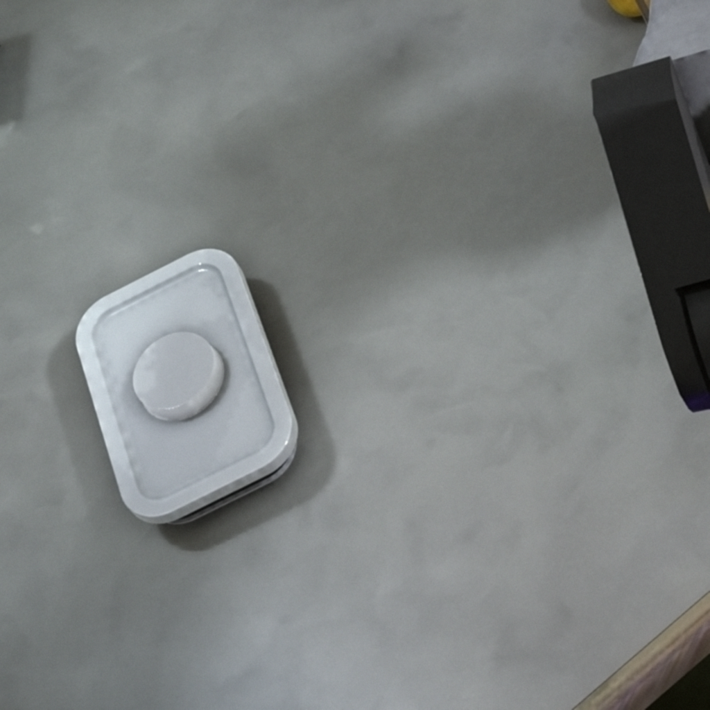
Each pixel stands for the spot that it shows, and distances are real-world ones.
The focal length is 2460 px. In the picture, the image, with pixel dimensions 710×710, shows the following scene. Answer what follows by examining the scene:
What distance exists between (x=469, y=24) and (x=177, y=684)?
1.446 ft

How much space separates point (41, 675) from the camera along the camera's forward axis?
135.3 centimetres

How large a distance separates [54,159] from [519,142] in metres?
0.31

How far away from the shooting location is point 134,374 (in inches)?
54.44

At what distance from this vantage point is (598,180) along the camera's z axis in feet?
4.55

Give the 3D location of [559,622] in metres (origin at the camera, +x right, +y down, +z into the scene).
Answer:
(0.105, 0.137, 1.254)

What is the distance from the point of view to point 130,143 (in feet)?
5.02

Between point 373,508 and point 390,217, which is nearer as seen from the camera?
point 373,508

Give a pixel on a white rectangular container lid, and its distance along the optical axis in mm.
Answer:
(206, 381), 1361 mm

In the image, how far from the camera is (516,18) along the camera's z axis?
146.9 centimetres

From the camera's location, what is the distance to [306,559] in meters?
1.33

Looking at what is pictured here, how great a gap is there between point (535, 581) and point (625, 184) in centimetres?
46.6

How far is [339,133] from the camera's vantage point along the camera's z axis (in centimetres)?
147.3

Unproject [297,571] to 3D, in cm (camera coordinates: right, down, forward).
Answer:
(-3.1, 11.7, 132.7)

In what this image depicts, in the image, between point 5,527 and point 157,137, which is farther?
point 157,137

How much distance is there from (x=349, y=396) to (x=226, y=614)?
14.2cm

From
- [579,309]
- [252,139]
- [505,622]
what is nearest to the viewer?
[505,622]

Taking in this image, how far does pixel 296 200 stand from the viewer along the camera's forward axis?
145.9 cm
